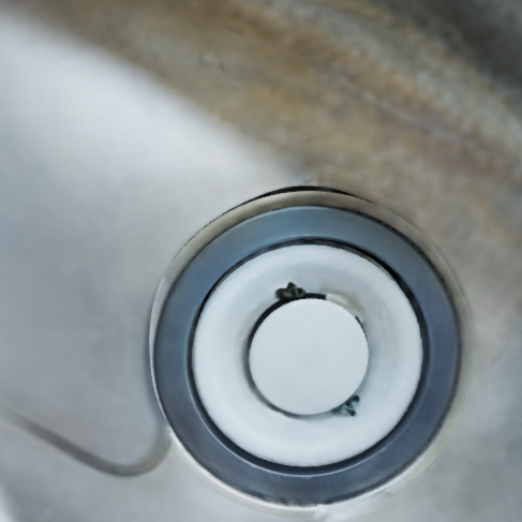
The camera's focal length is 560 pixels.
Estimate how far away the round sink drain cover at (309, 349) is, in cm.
34.9
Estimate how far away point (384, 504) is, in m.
0.34
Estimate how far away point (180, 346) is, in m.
0.33
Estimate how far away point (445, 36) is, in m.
0.25
